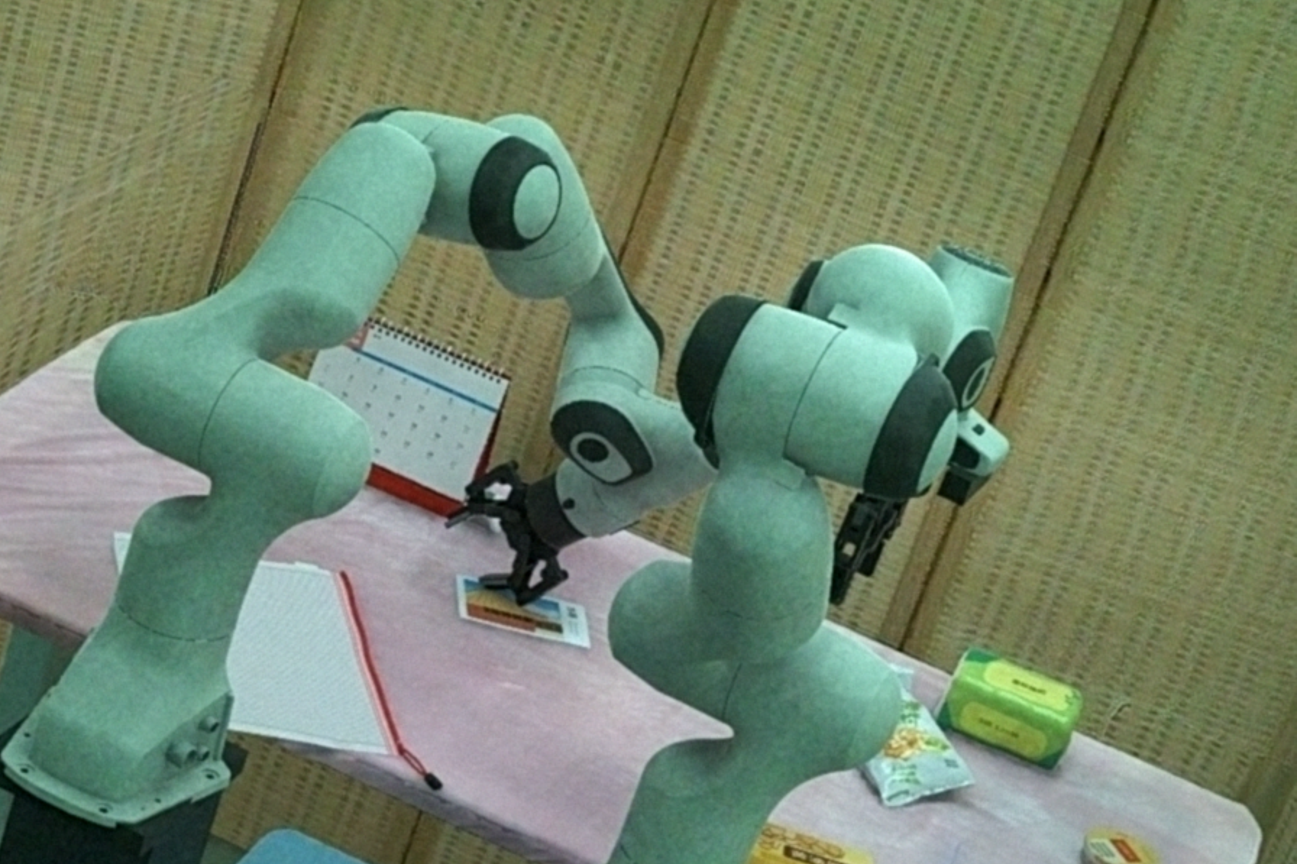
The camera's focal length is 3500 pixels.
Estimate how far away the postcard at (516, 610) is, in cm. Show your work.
True span ≈ 14.1 cm
Edges: (457, 595), (587, 628)
Span in pixels = √((587 − 457)² + (628 − 595)²) = 134 px
Depth = focal length × true span / span in pixels = 3500 × 14.1 / 134 = 368.3 cm
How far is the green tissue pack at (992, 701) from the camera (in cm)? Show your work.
True span ≈ 14.0 cm
Edges: (948, 683), (1072, 734)
Span in pixels = √((1072 − 948)² + (734 − 683)²) = 134 px
Depth = focal length × true span / span in pixels = 3500 × 14.0 / 134 = 365.7 cm
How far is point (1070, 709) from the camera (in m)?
3.67
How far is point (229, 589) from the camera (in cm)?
303.0
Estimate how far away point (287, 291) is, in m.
2.99
